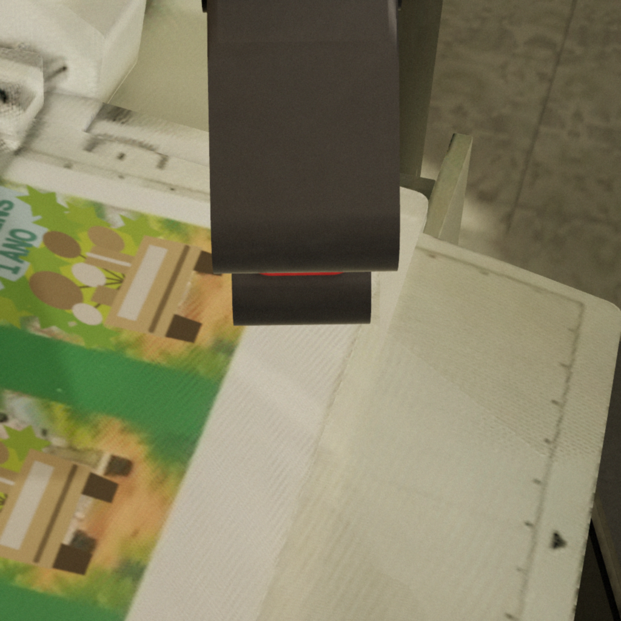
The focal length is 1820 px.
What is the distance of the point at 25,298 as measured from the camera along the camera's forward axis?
801 mm

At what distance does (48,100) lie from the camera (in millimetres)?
930

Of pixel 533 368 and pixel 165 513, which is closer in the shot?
pixel 165 513

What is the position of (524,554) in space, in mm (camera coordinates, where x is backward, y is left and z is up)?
(-734, -87, -99)

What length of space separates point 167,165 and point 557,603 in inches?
12.07

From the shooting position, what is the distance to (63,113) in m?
0.920

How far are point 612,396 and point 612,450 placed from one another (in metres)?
0.052

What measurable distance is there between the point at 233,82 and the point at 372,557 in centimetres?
38.6

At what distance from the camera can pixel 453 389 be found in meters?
0.800

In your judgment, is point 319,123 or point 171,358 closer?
point 319,123

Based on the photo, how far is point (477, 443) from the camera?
2.549ft

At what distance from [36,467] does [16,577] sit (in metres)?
0.058

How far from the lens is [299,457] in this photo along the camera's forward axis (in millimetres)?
748

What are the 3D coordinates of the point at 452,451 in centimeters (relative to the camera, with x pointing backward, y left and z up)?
(-77.0, -6.0, -6.0)

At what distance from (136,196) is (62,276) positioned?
0.072 metres

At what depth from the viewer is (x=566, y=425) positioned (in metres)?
0.798

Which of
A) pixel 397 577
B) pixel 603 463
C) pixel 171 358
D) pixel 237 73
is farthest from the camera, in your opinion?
pixel 603 463

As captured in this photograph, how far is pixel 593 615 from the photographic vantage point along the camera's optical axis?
3.768 feet

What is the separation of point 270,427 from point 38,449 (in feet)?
0.318

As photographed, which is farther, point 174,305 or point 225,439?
point 174,305

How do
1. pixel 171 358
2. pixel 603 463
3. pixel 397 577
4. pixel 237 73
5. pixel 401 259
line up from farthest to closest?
pixel 603 463 > pixel 401 259 > pixel 171 358 > pixel 397 577 > pixel 237 73

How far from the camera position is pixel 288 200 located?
36.1 cm

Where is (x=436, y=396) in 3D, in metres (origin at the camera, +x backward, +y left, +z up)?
(-0.794, -0.055, -0.038)
